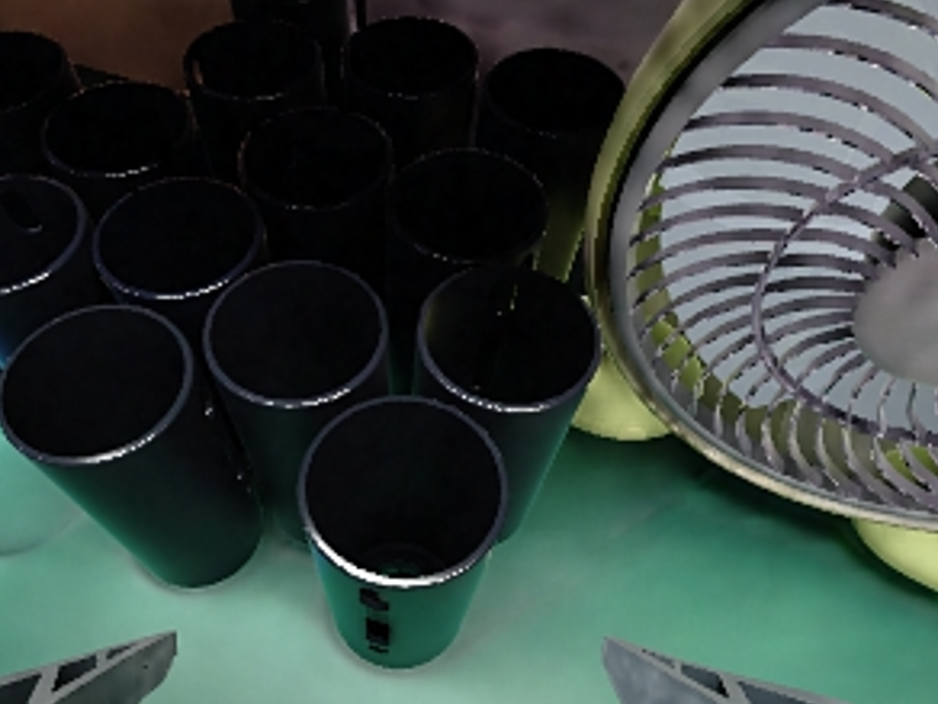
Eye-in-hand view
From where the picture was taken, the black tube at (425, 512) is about 0.230 metres away.
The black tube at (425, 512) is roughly 0.050 metres across.
